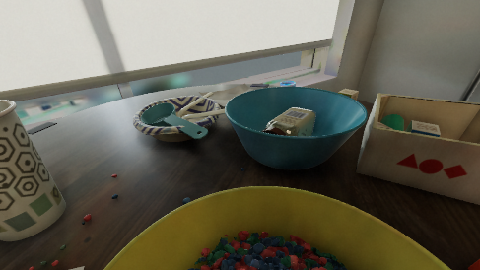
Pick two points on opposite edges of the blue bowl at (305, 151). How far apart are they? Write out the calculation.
Actual span ≈ 13.3 cm
Opposite edges: (233, 128), (358, 128)
Span in pixels = 358 − 233 = 125 px
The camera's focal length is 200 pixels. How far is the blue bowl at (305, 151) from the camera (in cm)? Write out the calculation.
Depth = focal length × actual span ÷ span in pixels = 200 × 13.3 ÷ 125 = 21.3 cm
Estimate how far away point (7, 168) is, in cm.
16.9
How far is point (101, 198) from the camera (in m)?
0.243
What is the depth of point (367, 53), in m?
1.443
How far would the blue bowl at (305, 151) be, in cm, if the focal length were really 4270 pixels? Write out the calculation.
Depth = focal length × actual span ÷ span in pixels = 4270 × 13.3 ÷ 125 = 454.3 cm
